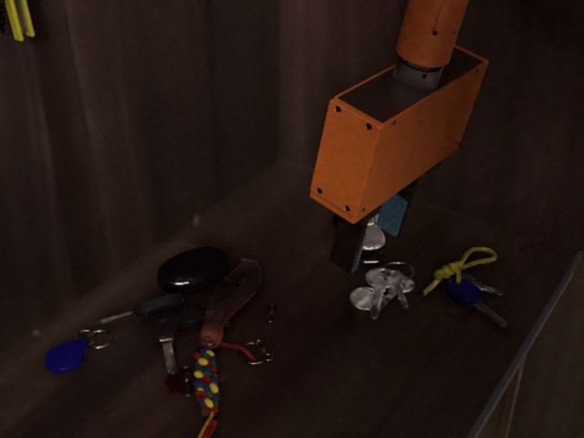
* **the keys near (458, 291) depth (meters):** 0.70
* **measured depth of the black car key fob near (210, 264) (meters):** 0.71
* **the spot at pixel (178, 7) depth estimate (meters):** 0.70
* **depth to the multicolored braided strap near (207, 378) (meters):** 0.60
